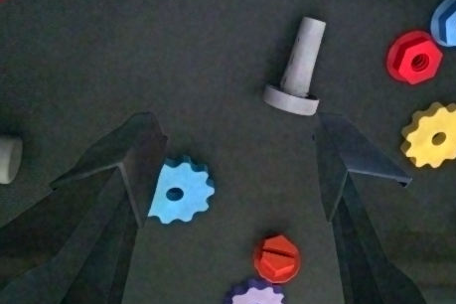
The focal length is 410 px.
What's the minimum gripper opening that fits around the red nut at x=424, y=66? Somewhere near 34 mm.
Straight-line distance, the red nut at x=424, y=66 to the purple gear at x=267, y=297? Just about 227 mm.
